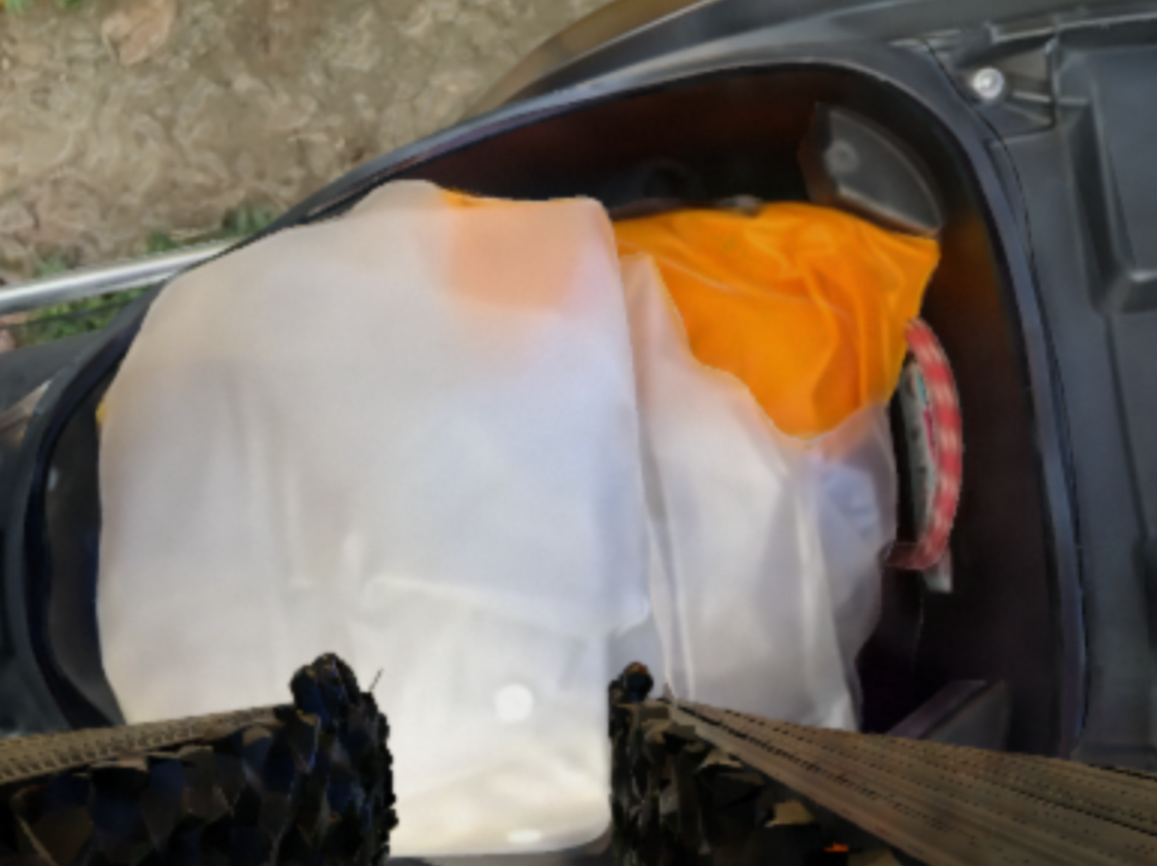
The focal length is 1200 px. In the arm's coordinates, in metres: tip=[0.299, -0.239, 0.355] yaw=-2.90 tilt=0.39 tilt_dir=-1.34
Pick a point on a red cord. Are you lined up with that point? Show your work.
Red cord: at (924, 444)
Going straight down, the gripper lands at: (550, 674)
Offset right in the picture ≈ 0.153 m
Offset up in the picture ≈ 0.092 m
Picture right, in the arm's axes = (cos(yaw), sin(yaw)) = (cos(-2.90), sin(-2.90)) = (-0.971, -0.239)
Picture up, in the arm's axes = (-sin(yaw), cos(yaw)) = (0.239, -0.971)
Move = offset right × picture right + offset up × picture up = 0.153 × (-0.971, -0.239) + 0.092 × (0.239, -0.971) = (-0.127, -0.126) m
Target = tip + move = (0.299, -0.239) + (-0.127, -0.126) = (0.172, -0.365) m
Length of the move = √((-0.127)² + (-0.126)²) = 0.179 m
Lined up (within 0.02 m)? 0.179 ≥ 0.02, so no
